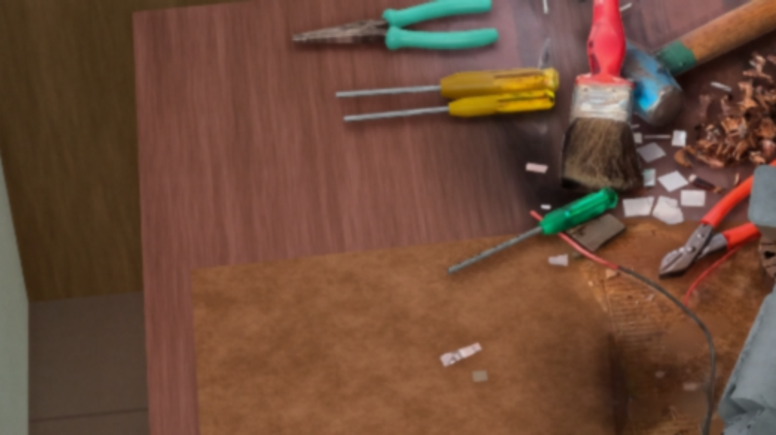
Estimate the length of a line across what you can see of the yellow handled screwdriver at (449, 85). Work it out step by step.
Actual size ≈ 19.1 cm
Opposite edges: (336, 93), (558, 79)
Apparent size = √((558 − 336)² + (93 − 79)²) = 222 px
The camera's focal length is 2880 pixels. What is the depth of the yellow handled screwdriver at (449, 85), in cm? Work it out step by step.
Depth = focal length × actual size / apparent size = 2880 × 19.1 / 222 = 247.8 cm
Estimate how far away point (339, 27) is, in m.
2.539
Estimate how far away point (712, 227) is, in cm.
233.0
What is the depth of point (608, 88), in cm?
241.7
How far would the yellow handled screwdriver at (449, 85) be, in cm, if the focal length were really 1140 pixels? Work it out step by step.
Depth = focal length × actual size / apparent size = 1140 × 19.1 / 222 = 98.1 cm
